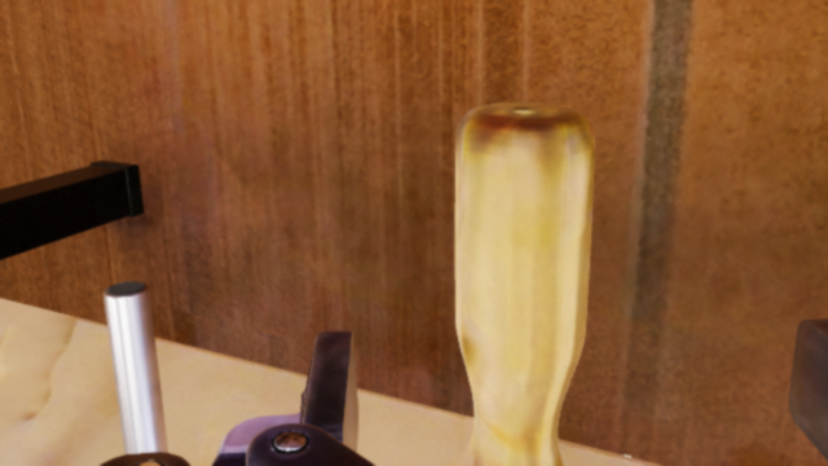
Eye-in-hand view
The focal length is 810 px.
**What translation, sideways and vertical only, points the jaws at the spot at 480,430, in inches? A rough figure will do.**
0 in left, 2 in down

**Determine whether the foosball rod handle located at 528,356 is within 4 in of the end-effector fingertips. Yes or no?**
yes

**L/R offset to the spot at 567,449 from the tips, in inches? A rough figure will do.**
3 in right

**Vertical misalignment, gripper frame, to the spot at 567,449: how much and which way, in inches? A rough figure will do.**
9 in down

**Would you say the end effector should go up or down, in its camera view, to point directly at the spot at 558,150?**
up

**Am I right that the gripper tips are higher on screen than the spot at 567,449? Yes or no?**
yes

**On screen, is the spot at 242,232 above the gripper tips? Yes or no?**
yes

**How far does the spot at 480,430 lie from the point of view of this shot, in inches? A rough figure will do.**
9 in

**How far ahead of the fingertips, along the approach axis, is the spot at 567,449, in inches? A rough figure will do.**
11 in

